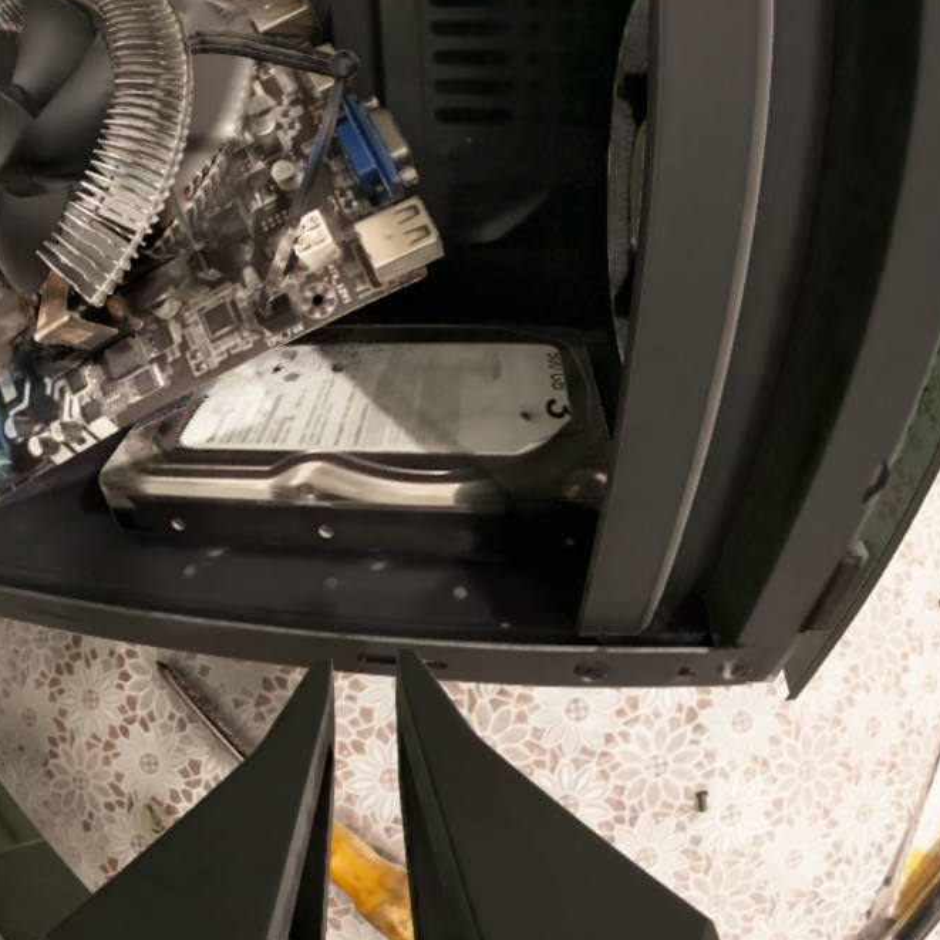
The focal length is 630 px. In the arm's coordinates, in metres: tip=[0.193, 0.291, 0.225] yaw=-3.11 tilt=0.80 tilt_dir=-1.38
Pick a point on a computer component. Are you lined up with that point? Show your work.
Computer component: pixel (110, 162)
Going straight down, the gripper lands at: (422, 679)
Error right in the image ~ -0.047 m
Error up in the image ~ 0.100 m
Image right, in the arm's axes = (cos(yaw), sin(yaw)) = (cos(-3.11), sin(-3.11)) = (-1.000, -0.032)
Image up, in the arm's axes = (-sin(yaw), cos(yaw)) = (0.032, -1.000)
Move = error right * image right + error up * image up = -0.047 * (-1.000, -0.032) + 0.100 * (0.032, -1.000) = (0.050, -0.098) m
New position = tip + move = (0.193, 0.291) + (0.050, -0.098) = (0.243, 0.193) m
Length of the move = sqrt(0.050**2 + (-0.098)**2) = 0.110 m
Lined up (within 0.02 m)? 0.110 >= 0.02, so no
